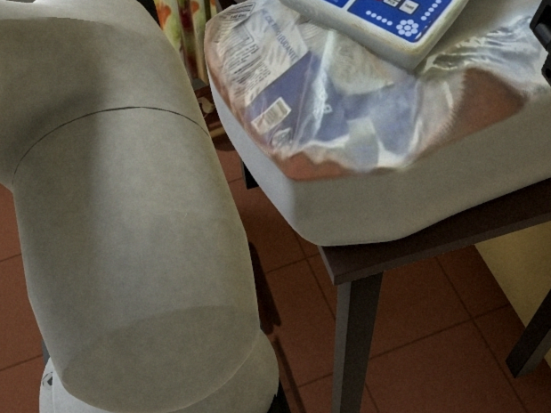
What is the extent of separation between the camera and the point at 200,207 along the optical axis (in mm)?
315

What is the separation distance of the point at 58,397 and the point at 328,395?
0.905 meters

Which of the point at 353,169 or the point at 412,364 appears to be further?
the point at 412,364

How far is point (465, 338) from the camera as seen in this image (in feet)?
4.813

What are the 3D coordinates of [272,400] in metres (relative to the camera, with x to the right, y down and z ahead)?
(-0.003, 0.177, 0.638)

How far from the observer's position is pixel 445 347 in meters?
1.459

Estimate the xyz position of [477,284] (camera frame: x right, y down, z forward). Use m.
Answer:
(0.440, 0.170, 1.531)

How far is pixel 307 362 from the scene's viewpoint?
1456mm

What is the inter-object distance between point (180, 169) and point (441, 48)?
36.1 cm

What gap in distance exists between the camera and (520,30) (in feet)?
2.016

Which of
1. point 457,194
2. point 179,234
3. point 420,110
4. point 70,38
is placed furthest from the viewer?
point 457,194

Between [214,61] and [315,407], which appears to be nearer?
[214,61]

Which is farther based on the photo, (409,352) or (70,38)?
(409,352)

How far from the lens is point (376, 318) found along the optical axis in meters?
1.501

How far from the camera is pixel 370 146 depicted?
0.605 m

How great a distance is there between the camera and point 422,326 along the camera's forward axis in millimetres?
1486

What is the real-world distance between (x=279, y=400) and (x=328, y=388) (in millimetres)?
790

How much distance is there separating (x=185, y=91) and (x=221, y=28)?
13.99 inches

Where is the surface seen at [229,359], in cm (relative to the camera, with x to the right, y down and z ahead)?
(-2.1, 6.8, 31.0)

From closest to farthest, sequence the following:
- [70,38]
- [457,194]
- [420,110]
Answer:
[70,38]
[420,110]
[457,194]

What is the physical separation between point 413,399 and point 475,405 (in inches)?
4.76

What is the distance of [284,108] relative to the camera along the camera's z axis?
630 mm

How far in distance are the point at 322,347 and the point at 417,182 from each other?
2.924ft
